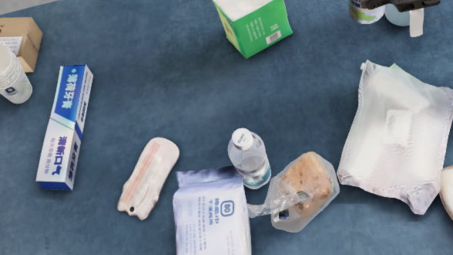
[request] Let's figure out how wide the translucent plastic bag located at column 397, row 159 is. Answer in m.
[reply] 0.151
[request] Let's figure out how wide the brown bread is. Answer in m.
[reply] 0.091
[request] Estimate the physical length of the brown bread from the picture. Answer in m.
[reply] 0.131
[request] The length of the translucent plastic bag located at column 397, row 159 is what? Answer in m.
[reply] 0.212
